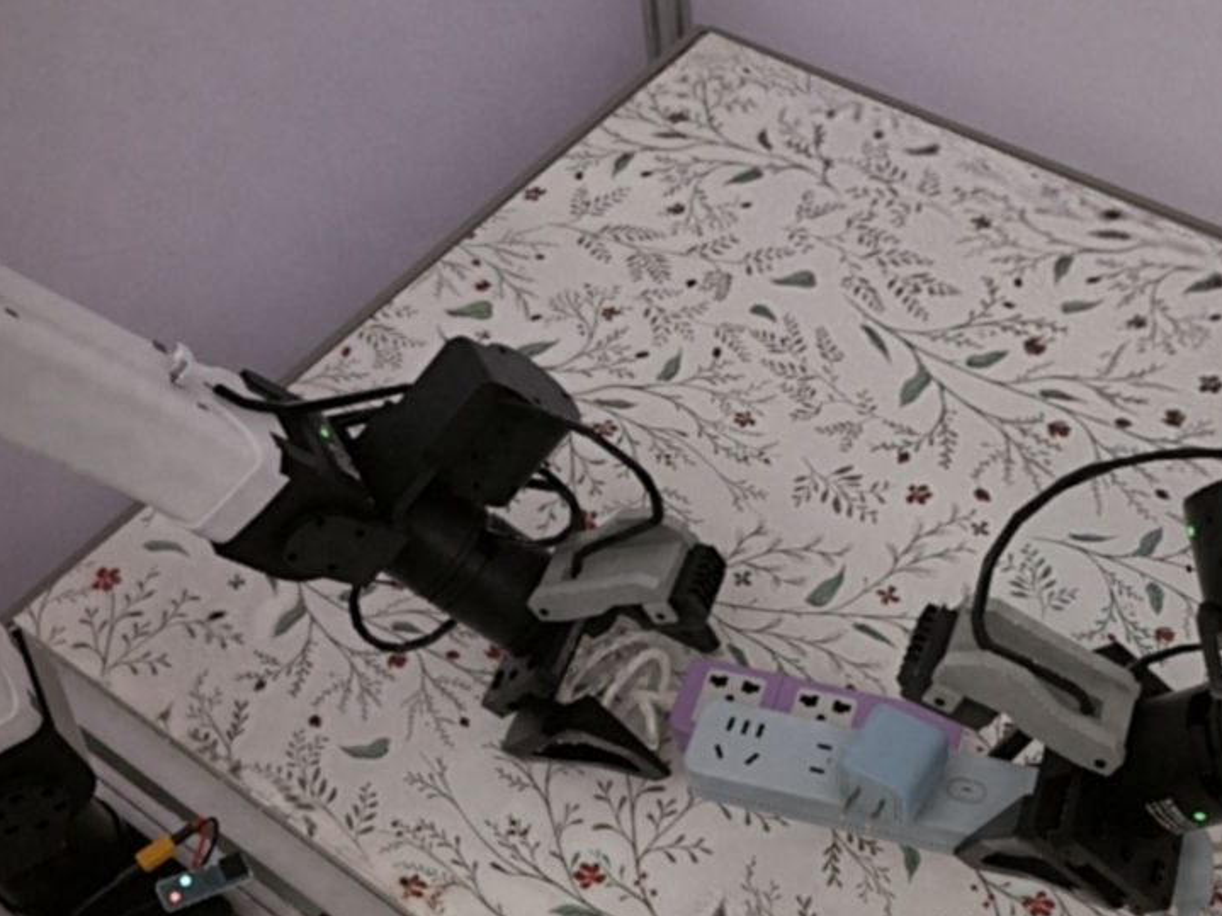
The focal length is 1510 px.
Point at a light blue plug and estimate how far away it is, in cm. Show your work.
Location: (901, 740)
Opposite edges: (864, 807), (919, 719)
Size in pixels = sqrt((919 - 864)^2 + (807 - 719)^2) = 104 px
Real size ≈ 4.8 cm
Distance from the camera = focal length * real size / size in pixels = 1510 * 4.8 / 104 = 69.7 cm
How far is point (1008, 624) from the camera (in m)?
0.608
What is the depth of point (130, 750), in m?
0.863
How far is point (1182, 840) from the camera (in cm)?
64.4
